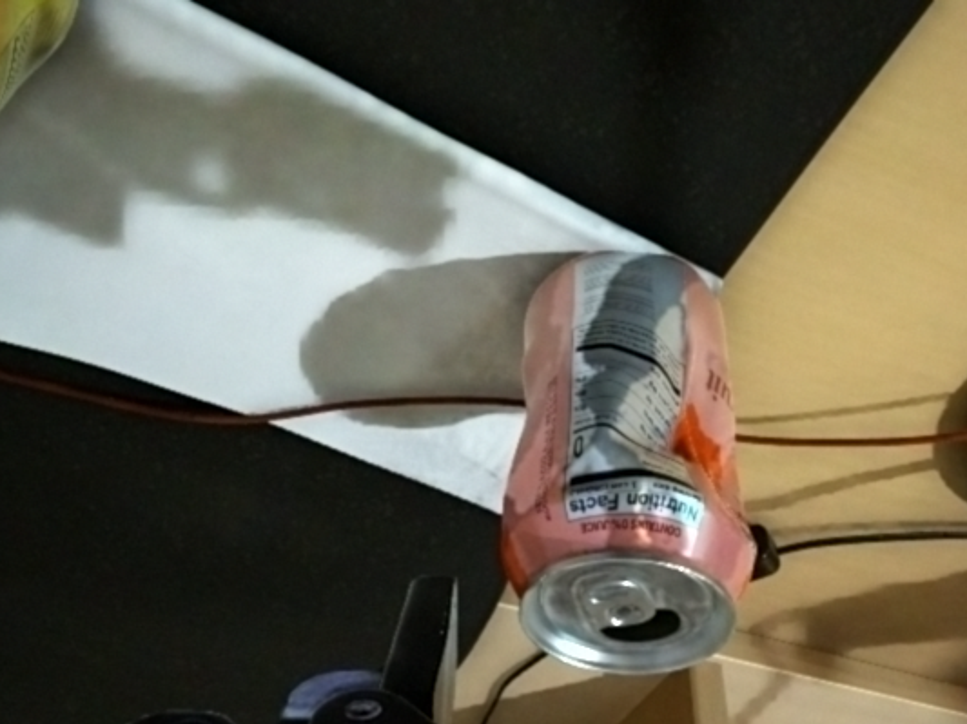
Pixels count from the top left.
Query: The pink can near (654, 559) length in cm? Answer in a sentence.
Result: That's around 12.1 centimeters.
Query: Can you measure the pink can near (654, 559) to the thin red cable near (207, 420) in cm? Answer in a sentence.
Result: It comes to 20.2 centimeters.
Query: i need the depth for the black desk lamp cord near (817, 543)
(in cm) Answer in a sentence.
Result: I'd say 39.8 centimeters.
